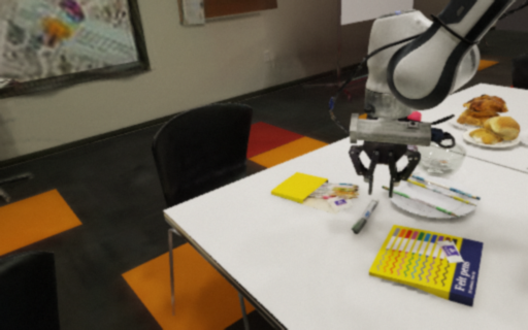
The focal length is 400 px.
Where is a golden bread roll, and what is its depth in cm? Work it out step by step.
Pixel: (512, 130)
Edges: (501, 116), (501, 137)
Size in pixels = 137 - 116 = 21 px
Real size ≈ 6.1 cm
Depth = focal length * real size / size in pixels = 400 * 6.1 / 21 = 116.2 cm
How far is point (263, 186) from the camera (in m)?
1.032
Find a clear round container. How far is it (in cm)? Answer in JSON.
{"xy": [442, 166], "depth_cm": 96.5}
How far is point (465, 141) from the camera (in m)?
1.190
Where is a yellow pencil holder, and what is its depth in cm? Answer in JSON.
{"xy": [297, 183], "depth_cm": 100.9}
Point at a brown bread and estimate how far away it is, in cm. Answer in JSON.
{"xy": [499, 105], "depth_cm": 125.0}
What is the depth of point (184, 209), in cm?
95.3
